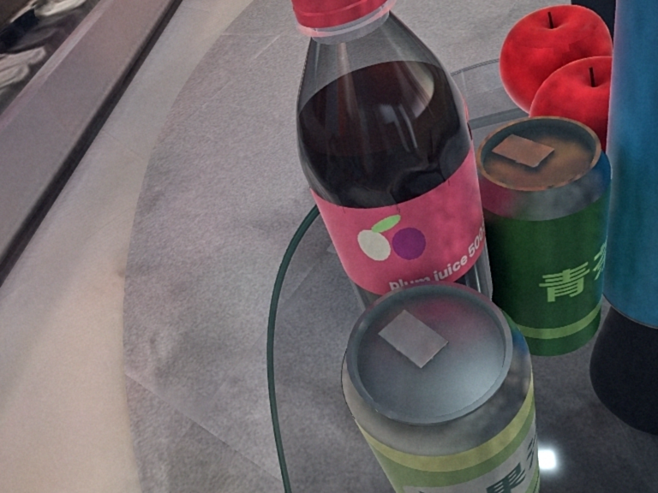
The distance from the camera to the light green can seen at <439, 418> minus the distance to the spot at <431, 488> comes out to -2.6 cm.
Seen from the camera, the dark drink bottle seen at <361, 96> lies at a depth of 16.9 cm.
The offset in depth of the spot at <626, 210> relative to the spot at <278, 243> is -77.2 cm.
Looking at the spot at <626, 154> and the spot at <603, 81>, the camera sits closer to the spot at <626, 154>.
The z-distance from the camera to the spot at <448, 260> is 21.1 cm.
